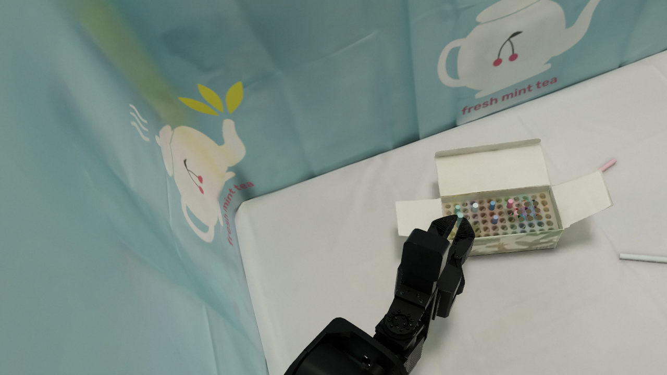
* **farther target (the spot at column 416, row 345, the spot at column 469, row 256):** spot at column 469, row 256
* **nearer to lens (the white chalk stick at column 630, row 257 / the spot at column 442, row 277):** spot at column 442, row 277
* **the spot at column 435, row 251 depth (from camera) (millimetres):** 562
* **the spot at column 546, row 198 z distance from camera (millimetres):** 814
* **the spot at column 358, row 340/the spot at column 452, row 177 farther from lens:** spot at column 452, row 177
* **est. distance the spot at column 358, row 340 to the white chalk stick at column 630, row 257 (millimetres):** 482
